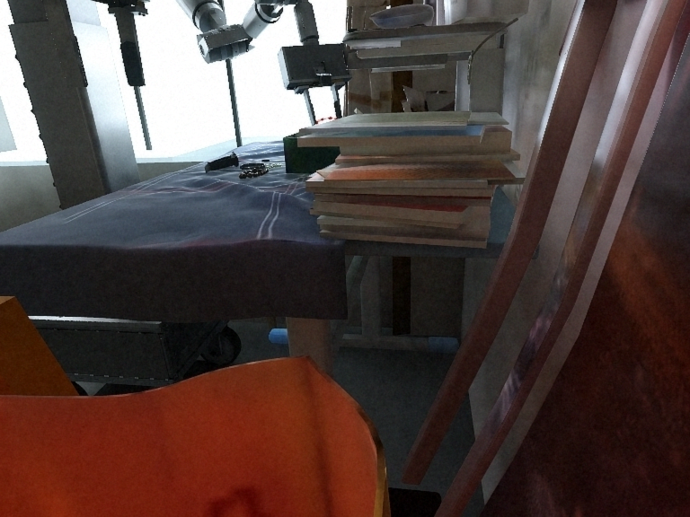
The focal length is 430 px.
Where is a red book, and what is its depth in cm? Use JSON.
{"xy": [388, 199], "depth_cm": 49.4}
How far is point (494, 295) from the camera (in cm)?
45.8
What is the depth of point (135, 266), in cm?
52.8
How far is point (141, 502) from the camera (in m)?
0.26
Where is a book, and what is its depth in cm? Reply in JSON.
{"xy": [445, 213], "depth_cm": 45.5}
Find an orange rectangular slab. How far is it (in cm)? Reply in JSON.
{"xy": [433, 173], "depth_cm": 48.5}
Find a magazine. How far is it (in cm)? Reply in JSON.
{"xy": [380, 230], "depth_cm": 50.6}
